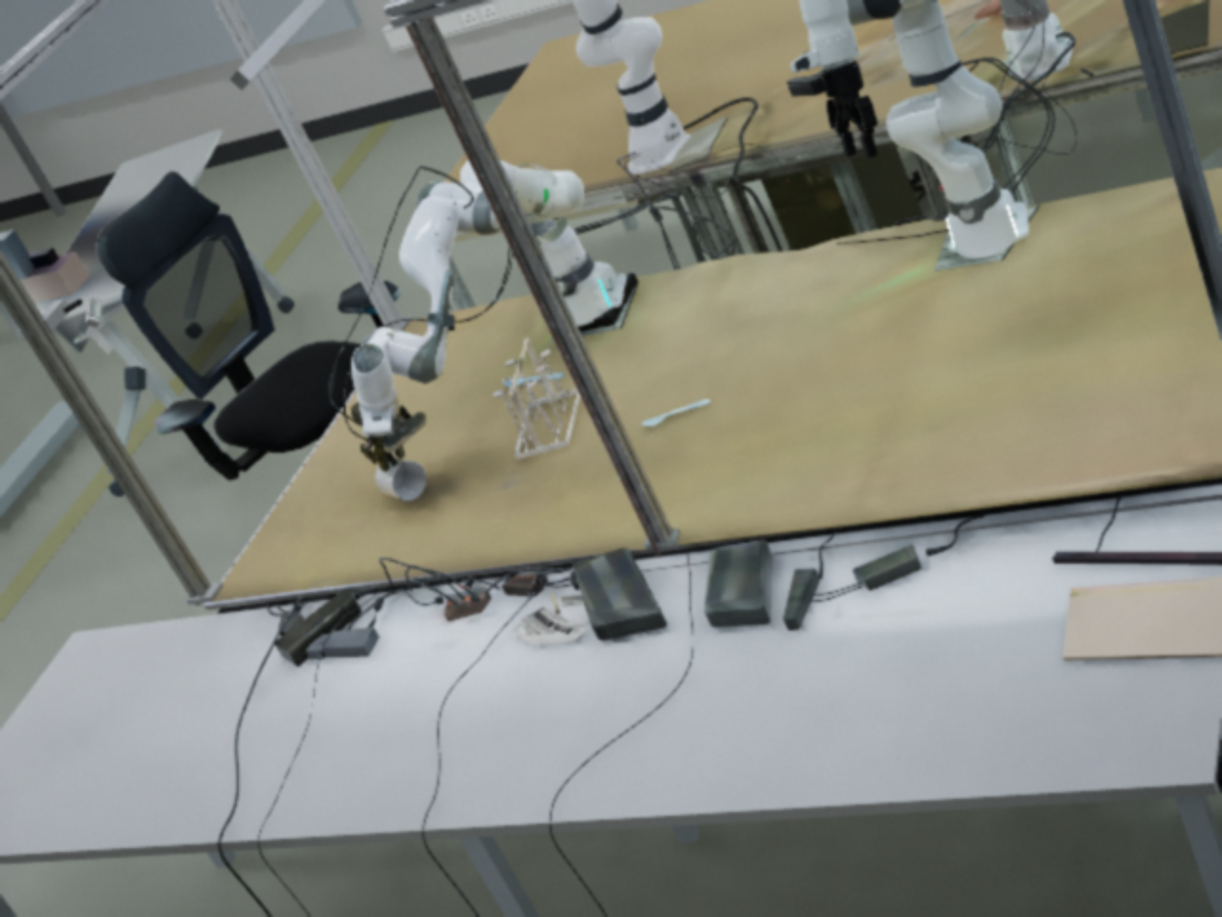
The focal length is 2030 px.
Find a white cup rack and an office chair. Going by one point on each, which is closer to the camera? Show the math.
White cup rack: pixel (539, 371), depth ≈ 464.9 cm
Office chair: pixel (170, 234), depth ≈ 610.7 cm
Depths: 464.9 < 610.7
Closer: white cup rack
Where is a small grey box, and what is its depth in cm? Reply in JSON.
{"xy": [354, 644], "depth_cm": 428.0}
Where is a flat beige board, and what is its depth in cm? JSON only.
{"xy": [1167, 627], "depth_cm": 335.9}
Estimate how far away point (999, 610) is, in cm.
358.1
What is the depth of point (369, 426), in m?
4.494
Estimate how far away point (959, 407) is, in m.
4.128
